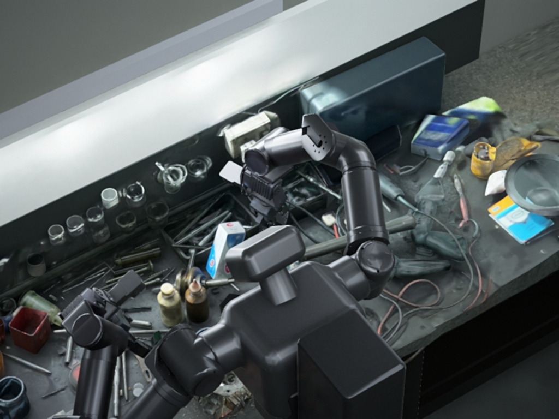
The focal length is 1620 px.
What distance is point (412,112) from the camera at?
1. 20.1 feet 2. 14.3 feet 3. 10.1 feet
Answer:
2.
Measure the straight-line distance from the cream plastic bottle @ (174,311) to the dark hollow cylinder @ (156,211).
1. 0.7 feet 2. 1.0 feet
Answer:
2.
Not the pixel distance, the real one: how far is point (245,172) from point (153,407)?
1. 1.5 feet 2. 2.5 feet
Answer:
2.
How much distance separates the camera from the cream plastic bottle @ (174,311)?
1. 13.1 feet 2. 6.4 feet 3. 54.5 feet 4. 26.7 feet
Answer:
1.
